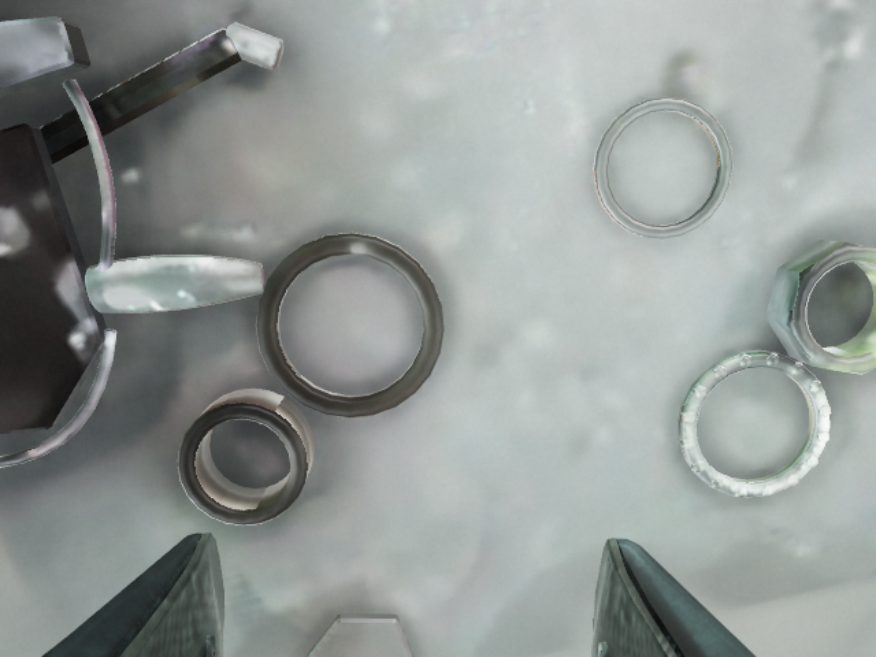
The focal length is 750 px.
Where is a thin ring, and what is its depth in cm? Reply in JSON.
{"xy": [645, 229], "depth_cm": 17.8}
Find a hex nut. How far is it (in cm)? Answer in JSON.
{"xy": [793, 308], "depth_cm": 17.3}
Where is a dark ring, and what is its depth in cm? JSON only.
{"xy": [270, 301], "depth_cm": 17.6}
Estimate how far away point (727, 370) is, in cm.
18.4
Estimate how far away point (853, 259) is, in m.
0.172
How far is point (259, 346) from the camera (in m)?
0.179
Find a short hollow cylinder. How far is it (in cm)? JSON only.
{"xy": [255, 509], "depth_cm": 17.5}
